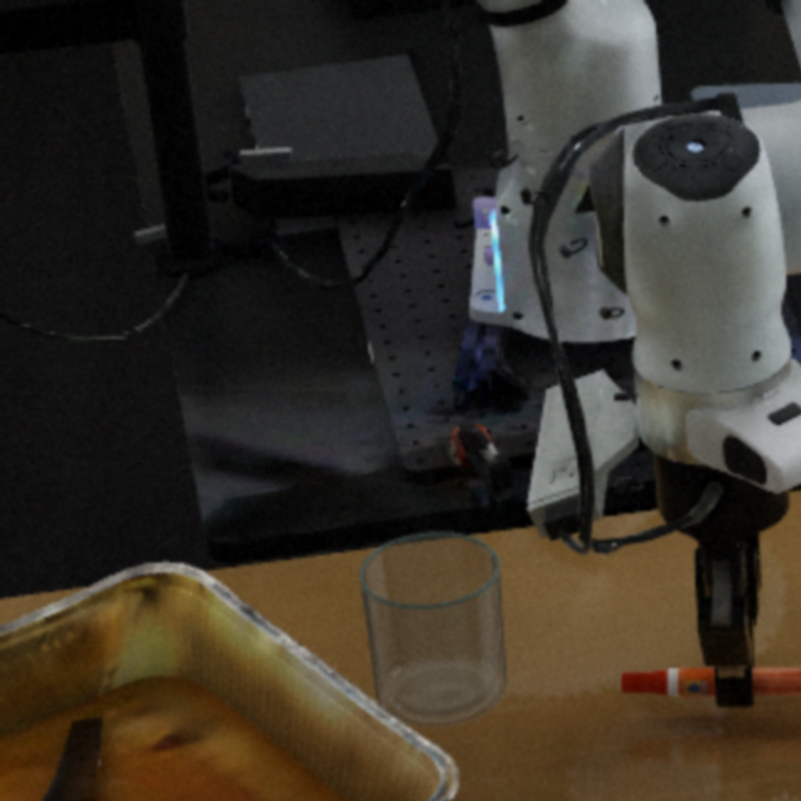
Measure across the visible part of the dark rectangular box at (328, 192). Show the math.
True size ≈ 4.6 cm
Opposite edges: (328, 157), (328, 215)
Apparent size = 215 - 157 = 58 px
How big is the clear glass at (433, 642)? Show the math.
True size ≈ 11.7 cm
Opposite edges: (427, 533), (439, 726)
Apparent size = √((439 - 427)² + (726 - 533)²) = 193 px
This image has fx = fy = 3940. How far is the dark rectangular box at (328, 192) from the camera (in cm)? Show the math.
Depth = focal length · true size / apparent size = 3940 · 4.6 / 58 = 312.5 cm
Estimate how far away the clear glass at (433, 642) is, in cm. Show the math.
Depth = focal length · true size / apparent size = 3940 · 11.7 / 193 = 238.8 cm
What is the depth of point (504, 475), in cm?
263.7
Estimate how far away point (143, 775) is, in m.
2.279
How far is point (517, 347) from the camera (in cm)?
284.3
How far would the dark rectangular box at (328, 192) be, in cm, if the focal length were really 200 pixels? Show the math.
Depth = focal length · true size / apparent size = 200 · 4.6 / 58 = 15.9 cm
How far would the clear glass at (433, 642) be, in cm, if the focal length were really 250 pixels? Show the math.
Depth = focal length · true size / apparent size = 250 · 11.7 / 193 = 15.2 cm
